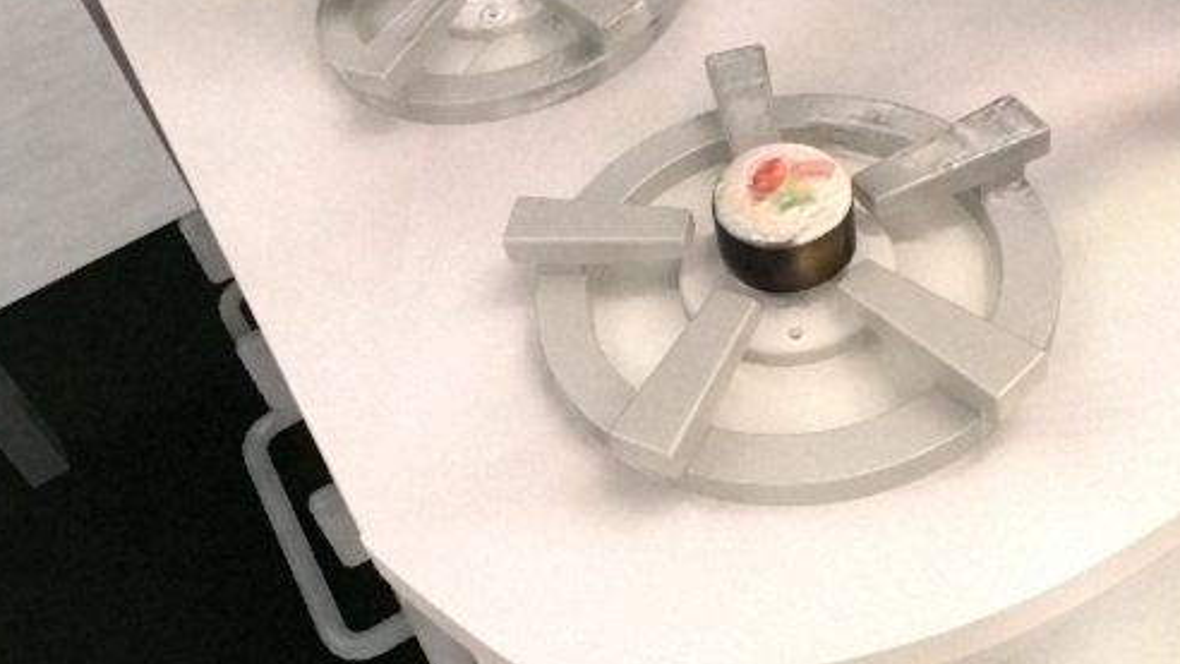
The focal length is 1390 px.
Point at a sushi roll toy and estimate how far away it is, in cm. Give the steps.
Position in the image: (799, 192)
Endpoints: (784, 144), (784, 299)
Size in the image = 299 − 144 = 155 px
True size ≈ 3.8 cm
Distance = focal length × true size / size in the image = 1390 × 3.8 / 155 = 34.1 cm
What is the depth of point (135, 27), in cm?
52.1
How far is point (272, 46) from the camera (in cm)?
49.0
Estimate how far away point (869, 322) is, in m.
0.319
